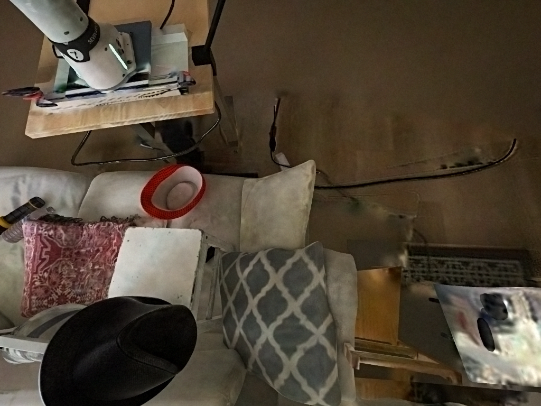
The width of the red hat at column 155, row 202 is 25.5 cm.
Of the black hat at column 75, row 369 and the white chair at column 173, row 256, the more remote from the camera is the white chair.
